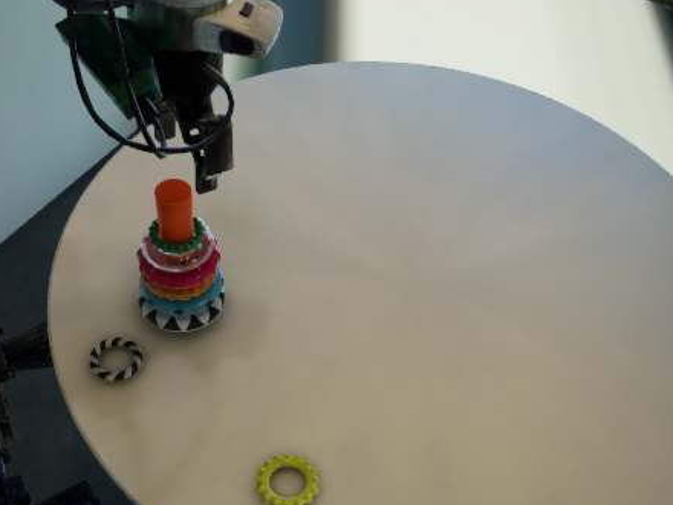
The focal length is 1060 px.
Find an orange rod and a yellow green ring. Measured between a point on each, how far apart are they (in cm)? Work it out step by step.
Orange rod: at (173, 228), depth ≈ 117.6 cm
Yellow green ring: at (309, 493), depth ≈ 113.8 cm
Gap in the image plane ≈ 32.5 cm
Depth gap = 117.6 - 113.8 = 3.8 cm
Distance = √(gap in the image plane² + depth gap²) = √(32.5² + 3.8²) = 32.7 cm
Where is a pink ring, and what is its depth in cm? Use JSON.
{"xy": [182, 282], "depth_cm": 120.7}
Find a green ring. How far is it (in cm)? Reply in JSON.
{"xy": [178, 248], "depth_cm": 118.7}
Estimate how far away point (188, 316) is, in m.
1.26
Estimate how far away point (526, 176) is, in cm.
151.6
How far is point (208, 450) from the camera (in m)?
1.17
